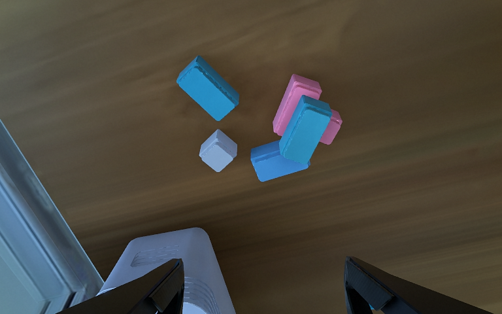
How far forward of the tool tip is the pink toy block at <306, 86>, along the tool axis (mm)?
The pink toy block at <306, 86>: 122 mm.
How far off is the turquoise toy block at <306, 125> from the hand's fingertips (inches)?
The turquoise toy block at <306, 125> is 4.4 in away.
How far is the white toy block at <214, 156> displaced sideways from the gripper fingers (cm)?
Should be 3.3 cm left.
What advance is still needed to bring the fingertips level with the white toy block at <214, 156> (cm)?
Still 12.7 cm.
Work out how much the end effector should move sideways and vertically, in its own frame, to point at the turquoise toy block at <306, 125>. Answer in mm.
The sideways and vertical offset from the gripper's axis to the turquoise toy block at <306, 125> is 29 mm right and 42 mm up.
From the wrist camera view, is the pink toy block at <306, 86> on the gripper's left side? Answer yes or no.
No
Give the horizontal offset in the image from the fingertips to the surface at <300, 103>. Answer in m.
0.026 m right, approximately.
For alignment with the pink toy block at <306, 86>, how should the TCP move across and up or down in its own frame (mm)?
To line the gripper up with the pink toy block at <306, 86> in its own frame, it should move 30 mm right and 63 mm up.
